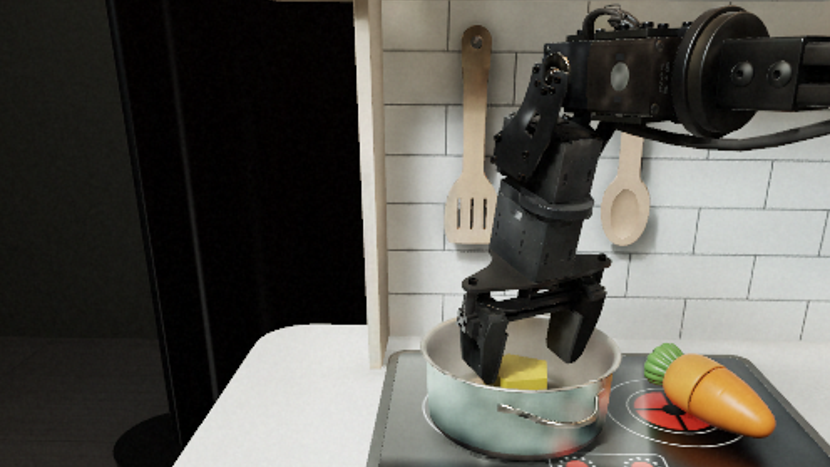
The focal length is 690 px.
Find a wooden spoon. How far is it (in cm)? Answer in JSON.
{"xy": [626, 205], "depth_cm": 51.8}
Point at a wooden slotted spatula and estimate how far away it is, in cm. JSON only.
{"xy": [474, 146], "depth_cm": 49.9}
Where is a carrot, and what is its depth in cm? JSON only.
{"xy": [733, 395], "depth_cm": 41.0}
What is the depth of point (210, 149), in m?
1.23
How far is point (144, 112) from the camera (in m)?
1.19
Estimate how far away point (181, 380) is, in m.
1.37
